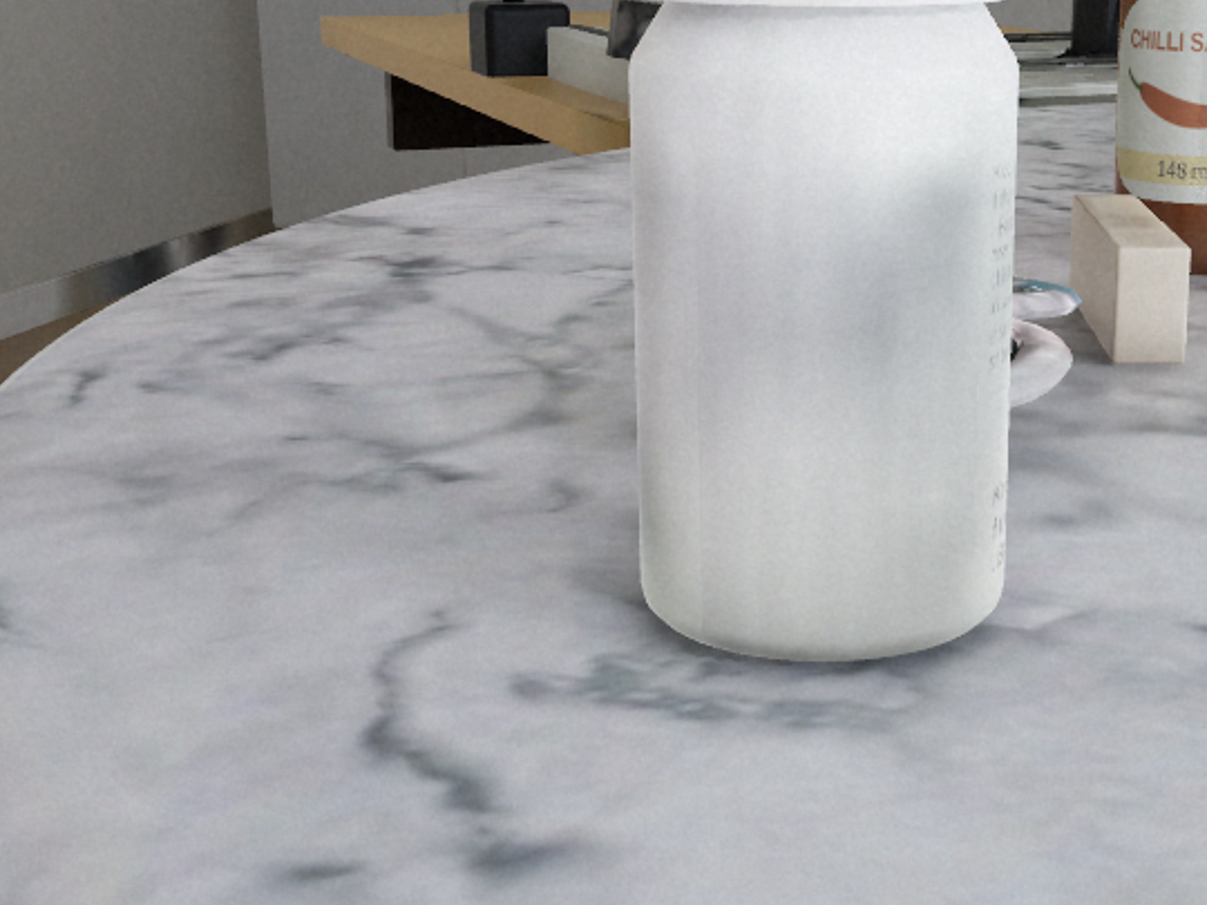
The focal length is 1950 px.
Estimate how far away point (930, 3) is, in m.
0.231
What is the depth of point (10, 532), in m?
0.300
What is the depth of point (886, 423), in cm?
24.0
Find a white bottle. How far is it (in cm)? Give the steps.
Position in the image: (886, 206)
Edge pixels: (635, 330), (1010, 332)
Size in pixels = √((1010 − 635)² + (332 − 330)²) = 375 px
Actual size ≈ 4.8 cm
Distance = focal length × actual size / size in pixels = 1950 × 4.8 / 375 = 25.0 cm
